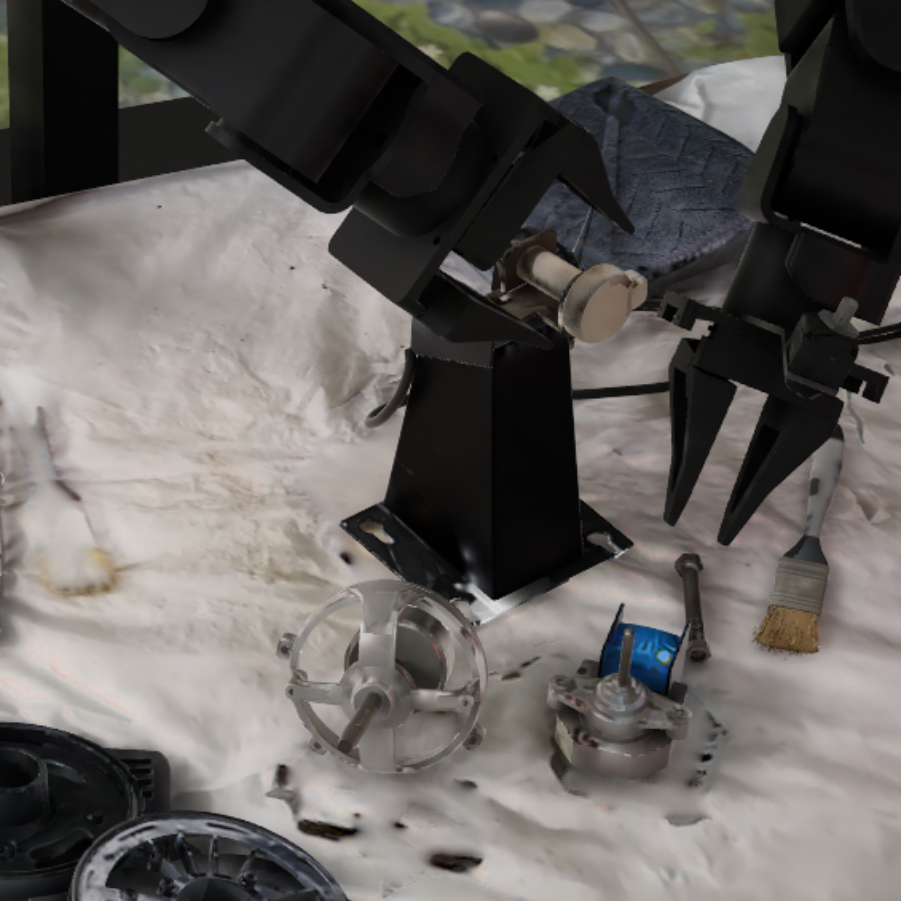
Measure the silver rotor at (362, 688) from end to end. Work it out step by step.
True size: about 8.8 cm
Endpoints: (298, 717), (479, 638)
Apparent size = sqrt((479 - 298)^2 + (717 - 638)^2) = 197 px
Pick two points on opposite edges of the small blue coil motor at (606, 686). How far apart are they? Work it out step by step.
True size: about 6.0 cm
Endpoints: (555, 674), (683, 705)
Apparent size = sqrt((683 - 555)^2 + (705 - 674)^2) = 132 px
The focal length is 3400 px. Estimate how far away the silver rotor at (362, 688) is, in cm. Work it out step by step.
Distance from the camera = focal length * true size / apparent size = 3400 * 8.8 / 197 = 151.9 cm
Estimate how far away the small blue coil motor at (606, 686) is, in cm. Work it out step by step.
Distance from the camera = focal length * true size / apparent size = 3400 * 6.0 / 132 = 154.5 cm
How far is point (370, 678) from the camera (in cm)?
145.9
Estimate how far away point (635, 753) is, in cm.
149.1
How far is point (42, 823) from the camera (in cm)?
144.3
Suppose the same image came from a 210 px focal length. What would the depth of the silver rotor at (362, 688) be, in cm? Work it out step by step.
Distance from the camera = focal length * true size / apparent size = 210 * 8.8 / 197 = 9.4 cm
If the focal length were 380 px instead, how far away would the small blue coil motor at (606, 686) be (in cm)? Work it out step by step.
Distance from the camera = focal length * true size / apparent size = 380 * 6.0 / 132 = 17.3 cm
